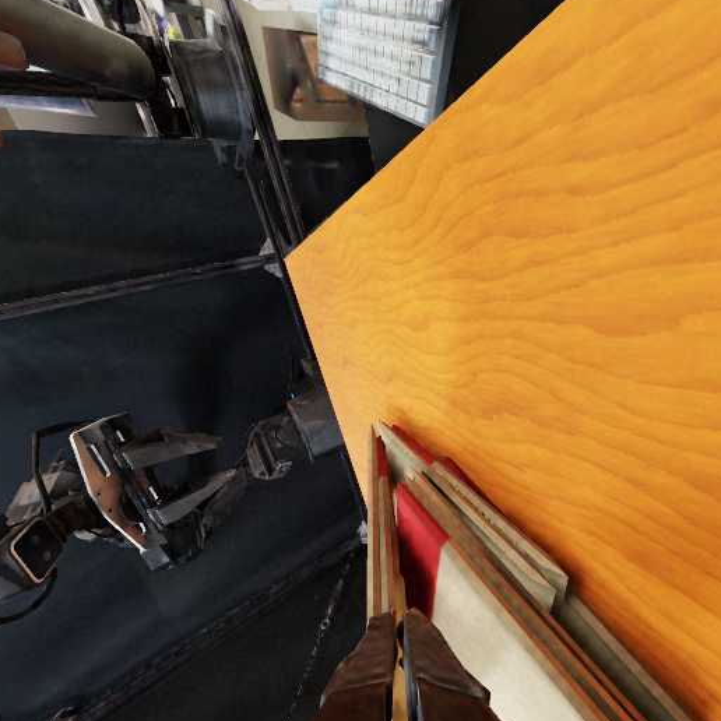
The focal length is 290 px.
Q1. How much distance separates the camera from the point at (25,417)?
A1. roughly 53.6 cm

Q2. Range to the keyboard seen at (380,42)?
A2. roughly 51.7 cm

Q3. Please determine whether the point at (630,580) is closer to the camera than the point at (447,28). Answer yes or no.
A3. yes

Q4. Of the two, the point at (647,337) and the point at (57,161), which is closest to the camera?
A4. the point at (647,337)

